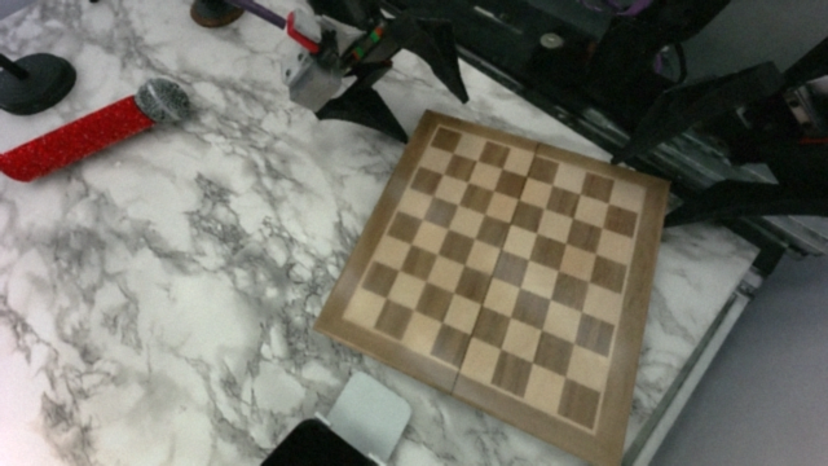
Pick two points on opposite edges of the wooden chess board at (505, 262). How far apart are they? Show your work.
Real span ≈ 28.9 cm
Opposite edges: (377, 201), (644, 329)
Apparent span = √((644 − 377)² + (329 − 201)²) = 296 px
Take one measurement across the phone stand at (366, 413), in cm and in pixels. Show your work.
Real span ≈ 6.7 cm
Opposite edges: (340, 393), (398, 438)
Apparent span = √((398 − 340)² + (438 − 393)²) = 73 px
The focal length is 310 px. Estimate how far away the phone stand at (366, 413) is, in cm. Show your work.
Depth = focal length × real span ÷ apparent span = 310 × 6.7 ÷ 73 = 28.5 cm
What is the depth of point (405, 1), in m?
0.502
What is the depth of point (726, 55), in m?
0.426
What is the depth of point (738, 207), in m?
0.286
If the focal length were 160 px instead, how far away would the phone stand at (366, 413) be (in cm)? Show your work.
Depth = focal length × real span ÷ apparent span = 160 × 6.7 ÷ 73 = 14.7 cm
